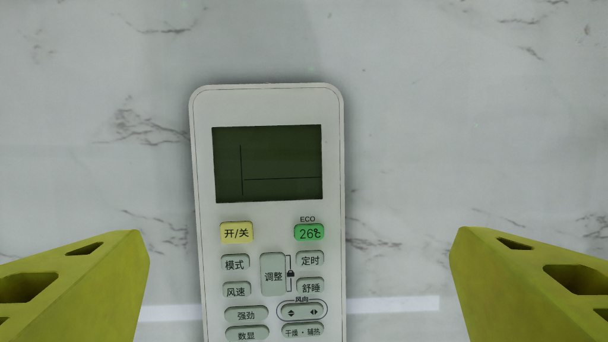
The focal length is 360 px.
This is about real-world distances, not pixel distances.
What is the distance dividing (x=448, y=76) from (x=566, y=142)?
59 mm

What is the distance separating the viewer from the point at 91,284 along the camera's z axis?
2.73 inches

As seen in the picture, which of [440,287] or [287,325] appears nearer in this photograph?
[287,325]

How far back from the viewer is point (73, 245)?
7.9cm

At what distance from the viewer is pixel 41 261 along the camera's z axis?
0.072m

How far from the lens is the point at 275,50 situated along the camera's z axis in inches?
5.53

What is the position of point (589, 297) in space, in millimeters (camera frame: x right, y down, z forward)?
(48, 21, 61)

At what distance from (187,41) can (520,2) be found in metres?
0.131

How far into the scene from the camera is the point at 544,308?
0.204ft

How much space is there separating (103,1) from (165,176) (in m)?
0.068

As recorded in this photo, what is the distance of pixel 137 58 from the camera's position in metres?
0.138

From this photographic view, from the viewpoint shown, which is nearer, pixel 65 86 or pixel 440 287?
pixel 65 86

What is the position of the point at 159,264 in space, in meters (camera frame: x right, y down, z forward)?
(-0.059, 0.038, 0.148)

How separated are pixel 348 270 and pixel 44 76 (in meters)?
0.141

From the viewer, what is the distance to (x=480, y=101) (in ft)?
0.486

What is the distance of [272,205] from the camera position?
13.0 centimetres
